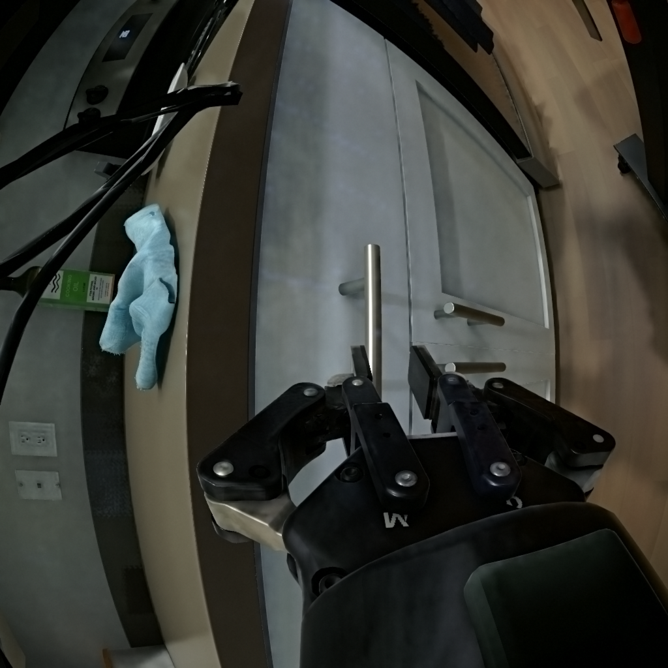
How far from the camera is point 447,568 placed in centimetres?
3.6

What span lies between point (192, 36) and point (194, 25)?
7.7cm

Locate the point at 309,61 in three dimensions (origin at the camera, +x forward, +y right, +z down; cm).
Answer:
(25.5, -2.4, -27.0)

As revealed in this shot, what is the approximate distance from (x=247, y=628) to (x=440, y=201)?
479mm

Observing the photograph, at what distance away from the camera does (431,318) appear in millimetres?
333

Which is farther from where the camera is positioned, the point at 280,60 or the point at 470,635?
the point at 280,60

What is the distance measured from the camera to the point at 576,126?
2.256 ft

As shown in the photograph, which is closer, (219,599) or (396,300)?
(219,599)

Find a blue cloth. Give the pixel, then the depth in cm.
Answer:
(143, 295), 19.9 cm

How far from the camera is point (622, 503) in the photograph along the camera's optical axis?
1.829 feet

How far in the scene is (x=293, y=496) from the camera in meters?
0.215

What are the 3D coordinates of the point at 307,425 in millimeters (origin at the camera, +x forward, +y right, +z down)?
(122, -10, 34)

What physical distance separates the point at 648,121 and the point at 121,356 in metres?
1.146

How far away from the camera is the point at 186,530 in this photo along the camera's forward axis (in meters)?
0.173

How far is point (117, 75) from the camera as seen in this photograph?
0.525m

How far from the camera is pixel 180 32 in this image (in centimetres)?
64.9

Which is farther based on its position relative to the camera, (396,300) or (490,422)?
(396,300)

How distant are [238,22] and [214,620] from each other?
511mm

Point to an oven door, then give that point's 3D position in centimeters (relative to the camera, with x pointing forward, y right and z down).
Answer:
[438, 29], at (39.8, 18.4, -54.0)
